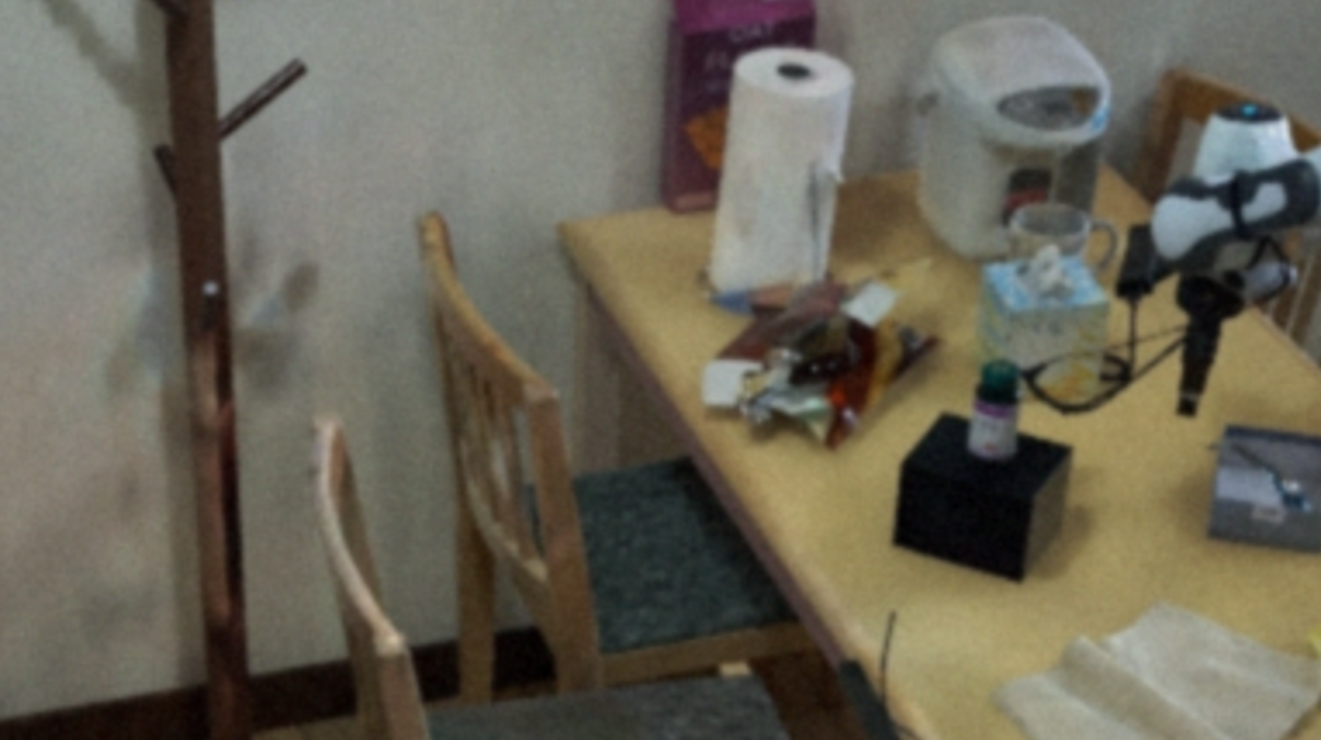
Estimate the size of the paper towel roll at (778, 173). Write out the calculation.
True span ≈ 31.2 cm
Endpoints: (760, 304), (797, 49)
Span in pixels = √((797 − 760)² + (304 − 49)²) = 258 px
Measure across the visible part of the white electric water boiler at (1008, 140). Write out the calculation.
True span ≈ 23.1 cm
Endpoints: (924, 140), (1103, 140)
Span in pixels = 1103 − 924 = 179 px
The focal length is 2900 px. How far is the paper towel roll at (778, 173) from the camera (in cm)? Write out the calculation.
Depth = focal length × true span ÷ span in pixels = 2900 × 31.2 ÷ 258 = 350.7 cm
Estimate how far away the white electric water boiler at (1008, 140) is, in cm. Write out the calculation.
Depth = focal length × true span ÷ span in pixels = 2900 × 23.1 ÷ 179 = 374.2 cm
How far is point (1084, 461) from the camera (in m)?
3.341
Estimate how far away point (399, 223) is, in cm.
381.4
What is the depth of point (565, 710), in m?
3.476
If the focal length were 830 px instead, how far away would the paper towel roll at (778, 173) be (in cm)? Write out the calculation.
Depth = focal length × true span ÷ span in pixels = 830 × 31.2 ÷ 258 = 100.4 cm
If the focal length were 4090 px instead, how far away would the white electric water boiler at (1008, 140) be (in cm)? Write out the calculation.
Depth = focal length × true span ÷ span in pixels = 4090 × 23.1 ÷ 179 = 527.8 cm
